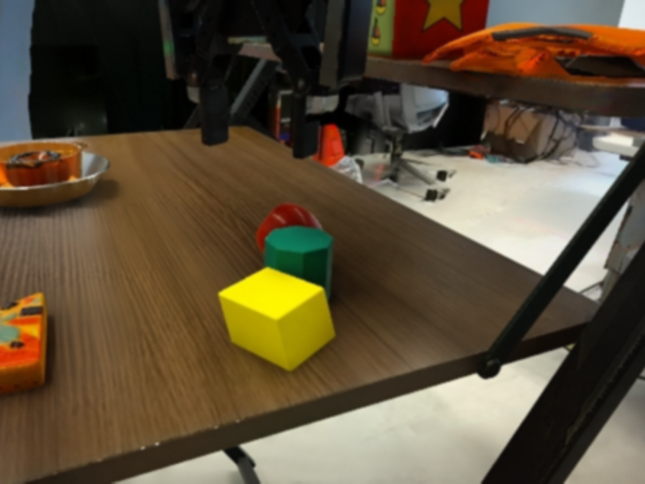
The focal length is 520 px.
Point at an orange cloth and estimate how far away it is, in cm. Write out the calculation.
Pixel: (539, 43)
Edge pixels: (559, 73), (561, 25)
Size in the image = √((561 − 559)² + (73 − 25)²) = 48 px
True size ≈ 2.5 cm
Distance = focal length × true size ÷ size in the image = 520 × 2.5 ÷ 48 = 27.1 cm
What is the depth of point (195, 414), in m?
0.222
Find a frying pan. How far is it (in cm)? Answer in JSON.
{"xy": [14, 196], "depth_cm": 44.5}
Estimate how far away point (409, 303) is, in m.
0.311
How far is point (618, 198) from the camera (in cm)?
25.5
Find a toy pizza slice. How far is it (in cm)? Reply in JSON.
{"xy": [4, 350], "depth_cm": 23.9}
